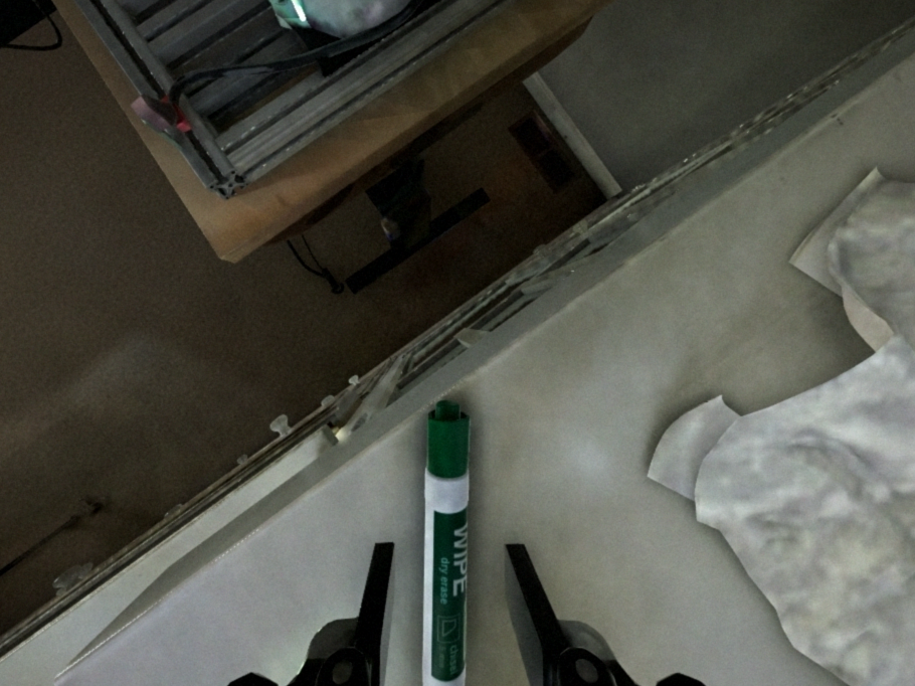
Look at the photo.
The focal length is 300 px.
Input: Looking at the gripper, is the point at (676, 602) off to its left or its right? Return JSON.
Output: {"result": "right"}
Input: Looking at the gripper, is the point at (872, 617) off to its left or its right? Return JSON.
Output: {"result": "right"}
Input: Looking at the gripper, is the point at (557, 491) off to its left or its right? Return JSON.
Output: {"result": "right"}
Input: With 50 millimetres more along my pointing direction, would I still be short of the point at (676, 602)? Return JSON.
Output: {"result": false}
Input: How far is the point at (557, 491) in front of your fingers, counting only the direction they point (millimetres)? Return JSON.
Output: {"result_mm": 21}
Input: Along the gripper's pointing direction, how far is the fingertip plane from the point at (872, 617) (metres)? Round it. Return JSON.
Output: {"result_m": 0.01}
